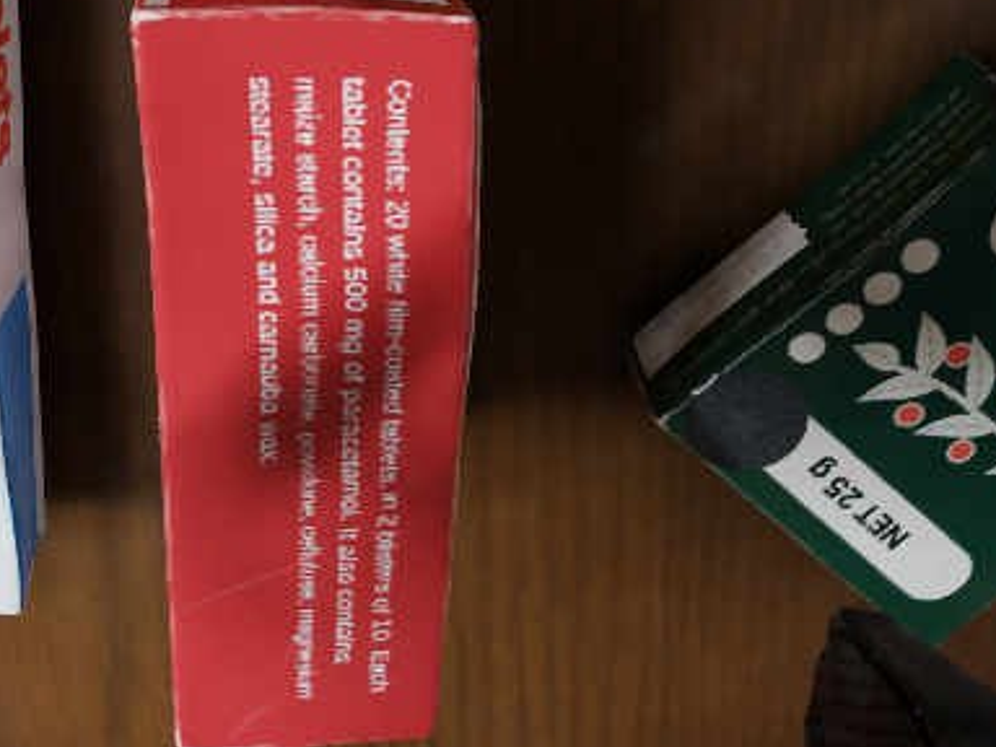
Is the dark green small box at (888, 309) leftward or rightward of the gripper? right
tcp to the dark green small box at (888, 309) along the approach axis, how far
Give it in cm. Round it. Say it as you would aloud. seven centimetres
